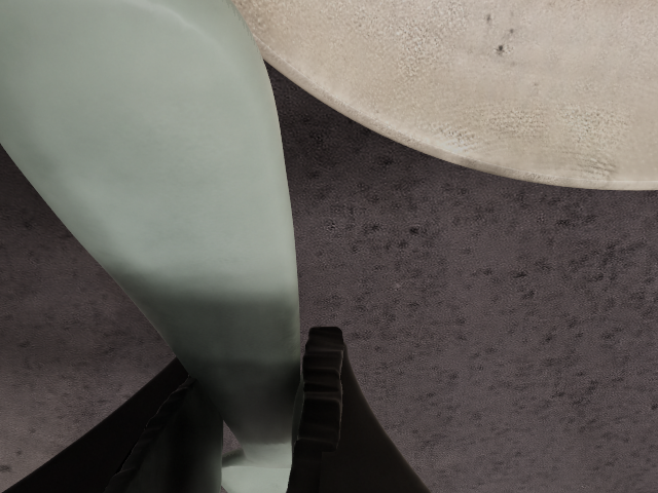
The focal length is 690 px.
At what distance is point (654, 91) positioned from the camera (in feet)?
0.457

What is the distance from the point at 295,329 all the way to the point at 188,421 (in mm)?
20

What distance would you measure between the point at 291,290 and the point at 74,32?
3.9 centimetres

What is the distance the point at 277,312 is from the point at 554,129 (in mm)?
85

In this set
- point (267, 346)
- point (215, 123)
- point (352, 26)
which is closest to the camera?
point (215, 123)

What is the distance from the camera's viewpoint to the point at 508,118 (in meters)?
0.138

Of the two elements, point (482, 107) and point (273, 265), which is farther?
point (482, 107)

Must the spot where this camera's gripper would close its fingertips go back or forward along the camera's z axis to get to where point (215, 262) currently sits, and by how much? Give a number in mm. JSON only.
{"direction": "back", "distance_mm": 46}

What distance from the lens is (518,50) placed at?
0.138 m

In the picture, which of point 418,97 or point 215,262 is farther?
point 418,97

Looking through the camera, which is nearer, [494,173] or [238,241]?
[238,241]

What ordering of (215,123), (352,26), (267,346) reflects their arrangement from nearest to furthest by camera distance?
(215,123) < (267,346) < (352,26)

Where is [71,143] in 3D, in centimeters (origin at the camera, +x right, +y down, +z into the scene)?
(-1.9, -0.8, 5.2)

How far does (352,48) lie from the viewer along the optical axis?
5.08 inches

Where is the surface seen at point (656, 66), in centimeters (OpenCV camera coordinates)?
(6.6, -3.7, 13.9)

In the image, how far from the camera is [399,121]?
131mm

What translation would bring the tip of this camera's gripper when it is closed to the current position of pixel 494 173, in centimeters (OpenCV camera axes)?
(4.4, -4.0, 2.3)

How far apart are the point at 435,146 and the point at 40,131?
0.092 meters

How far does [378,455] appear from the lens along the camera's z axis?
7.3 cm

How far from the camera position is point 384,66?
0.132 meters

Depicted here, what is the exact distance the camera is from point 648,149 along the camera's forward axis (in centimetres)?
13.8

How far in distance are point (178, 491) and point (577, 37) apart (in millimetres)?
112

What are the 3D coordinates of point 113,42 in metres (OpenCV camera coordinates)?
(-0.014, -0.013, 0.044)

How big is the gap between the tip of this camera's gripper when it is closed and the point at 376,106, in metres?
0.057

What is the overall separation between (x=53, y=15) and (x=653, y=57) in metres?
0.128

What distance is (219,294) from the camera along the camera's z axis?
0.074 m
